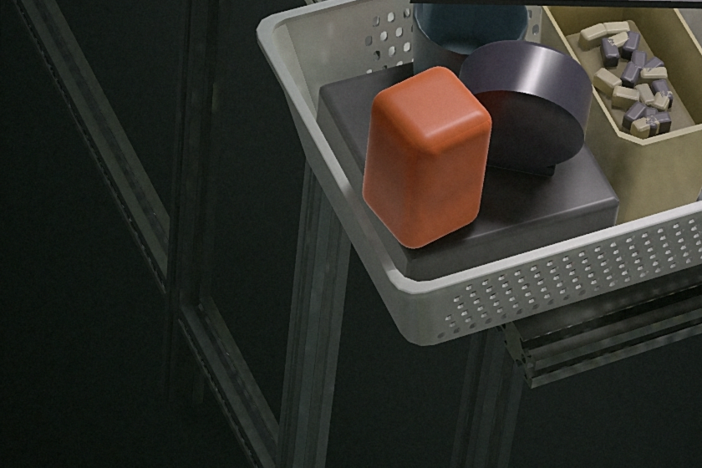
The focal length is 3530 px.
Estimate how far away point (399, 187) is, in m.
2.178
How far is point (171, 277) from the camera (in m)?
3.030
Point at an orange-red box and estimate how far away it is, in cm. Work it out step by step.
Position in the image: (442, 146)
Edge pixels: (416, 248), (437, 66)
Apparent size = sqrt((437 - 416)^2 + (248 - 66)^2) = 183 px
Real size ≈ 11.6 cm
Depth = focal length * real size / apparent size = 3530 * 11.6 / 183 = 223.8 cm
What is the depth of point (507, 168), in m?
2.267
